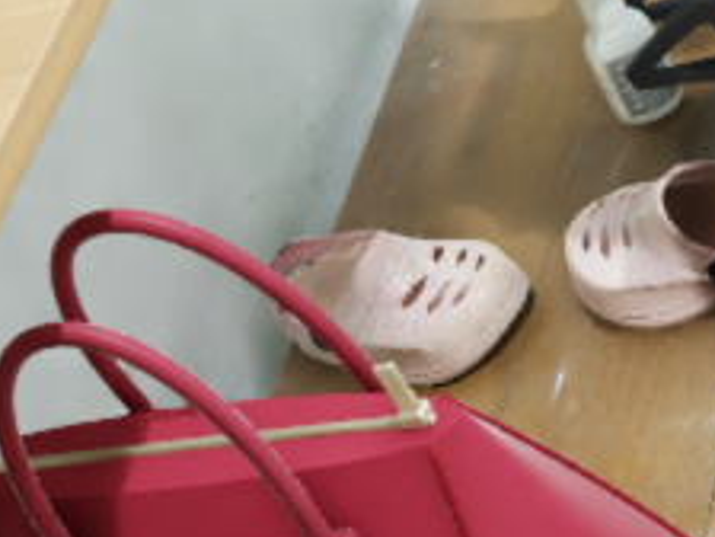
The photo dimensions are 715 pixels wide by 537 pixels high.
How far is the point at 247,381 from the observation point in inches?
61.32

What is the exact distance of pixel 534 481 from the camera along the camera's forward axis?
1055 millimetres

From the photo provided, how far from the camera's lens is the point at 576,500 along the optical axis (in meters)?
1.08

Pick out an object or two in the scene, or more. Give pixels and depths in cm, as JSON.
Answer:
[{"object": "pink foam clog", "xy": [675, 234], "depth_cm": 136.8}]

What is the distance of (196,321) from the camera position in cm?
152.2

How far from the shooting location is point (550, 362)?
4.684ft

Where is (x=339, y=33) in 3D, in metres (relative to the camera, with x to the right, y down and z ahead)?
(-0.011, -0.144, 1.699)

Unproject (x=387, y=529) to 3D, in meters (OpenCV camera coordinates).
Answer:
(0.012, 0.099, 1.045)

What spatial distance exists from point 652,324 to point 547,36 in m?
0.29

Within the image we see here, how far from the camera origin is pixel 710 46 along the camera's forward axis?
155.6 centimetres

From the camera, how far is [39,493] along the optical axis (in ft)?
3.56

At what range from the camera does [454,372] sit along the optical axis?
4.734 ft
